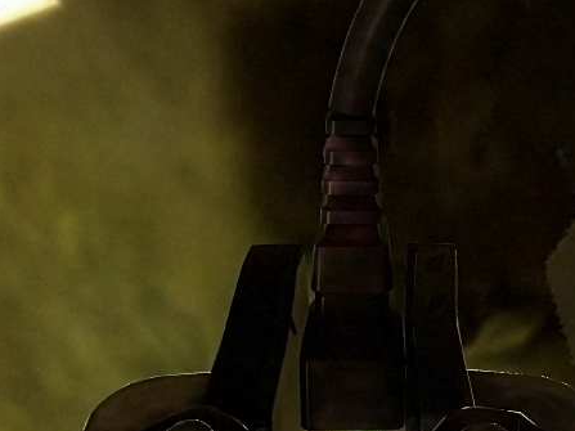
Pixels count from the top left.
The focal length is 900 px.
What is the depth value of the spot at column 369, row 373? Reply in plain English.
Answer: The spot at column 369, row 373 has a depth from the camera of 10.9 cm.
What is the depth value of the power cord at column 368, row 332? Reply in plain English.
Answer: The power cord at column 368, row 332 has a depth from the camera of 11.0 cm.
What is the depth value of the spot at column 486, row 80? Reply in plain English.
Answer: The spot at column 486, row 80 has a depth from the camera of 12.6 cm.
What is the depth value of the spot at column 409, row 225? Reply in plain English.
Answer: The spot at column 409, row 225 has a depth from the camera of 13.7 cm.
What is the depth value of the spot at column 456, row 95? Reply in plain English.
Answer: The spot at column 456, row 95 has a depth from the camera of 12.7 cm.
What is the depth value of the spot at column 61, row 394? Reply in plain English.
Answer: The spot at column 61, row 394 has a depth from the camera of 15.8 cm.
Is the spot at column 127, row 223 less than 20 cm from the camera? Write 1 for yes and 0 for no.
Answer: 1
